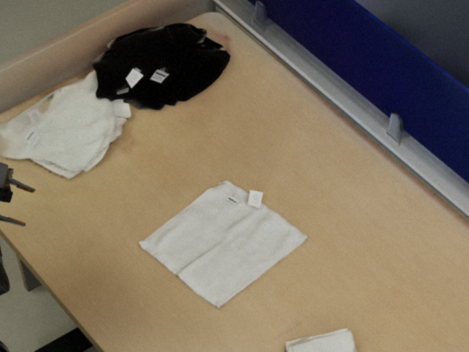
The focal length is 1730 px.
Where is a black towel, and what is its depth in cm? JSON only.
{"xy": [180, 32], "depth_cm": 464.9}
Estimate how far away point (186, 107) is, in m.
4.609
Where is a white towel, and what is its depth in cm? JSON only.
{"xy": [77, 141], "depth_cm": 449.1}
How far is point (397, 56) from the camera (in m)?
4.164
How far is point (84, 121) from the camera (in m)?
4.536
